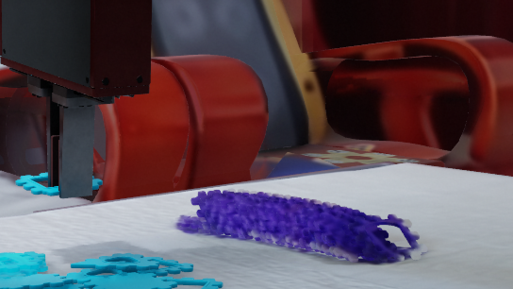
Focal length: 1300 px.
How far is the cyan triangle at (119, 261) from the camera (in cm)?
95.2
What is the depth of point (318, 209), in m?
1.053
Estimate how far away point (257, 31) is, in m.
2.455
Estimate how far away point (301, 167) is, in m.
2.078
